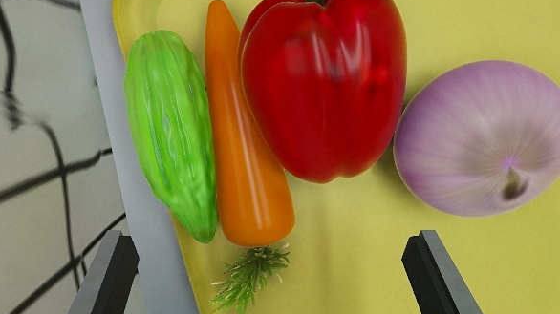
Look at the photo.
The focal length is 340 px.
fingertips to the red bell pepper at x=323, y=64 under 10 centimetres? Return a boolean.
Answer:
true
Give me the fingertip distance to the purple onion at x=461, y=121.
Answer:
11.0 centimetres
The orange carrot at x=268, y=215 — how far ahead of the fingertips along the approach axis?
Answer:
6.5 centimetres
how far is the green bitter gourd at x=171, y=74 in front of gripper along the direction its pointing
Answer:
10.7 centimetres
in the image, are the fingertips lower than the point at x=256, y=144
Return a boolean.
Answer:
true
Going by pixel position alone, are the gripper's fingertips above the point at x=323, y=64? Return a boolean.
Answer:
false
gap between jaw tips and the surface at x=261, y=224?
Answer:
8.9 centimetres
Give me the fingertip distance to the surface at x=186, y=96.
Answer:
11.0 centimetres
